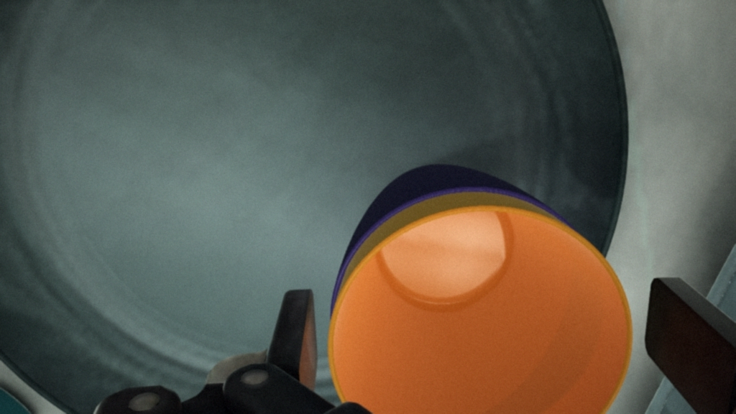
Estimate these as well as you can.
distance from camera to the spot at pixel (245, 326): 27 cm
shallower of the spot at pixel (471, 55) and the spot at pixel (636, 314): the spot at pixel (471, 55)
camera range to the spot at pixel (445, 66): 23 cm
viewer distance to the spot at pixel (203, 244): 25 cm
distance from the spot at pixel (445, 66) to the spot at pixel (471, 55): 1 cm
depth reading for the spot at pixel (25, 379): 23 cm
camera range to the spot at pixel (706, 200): 26 cm
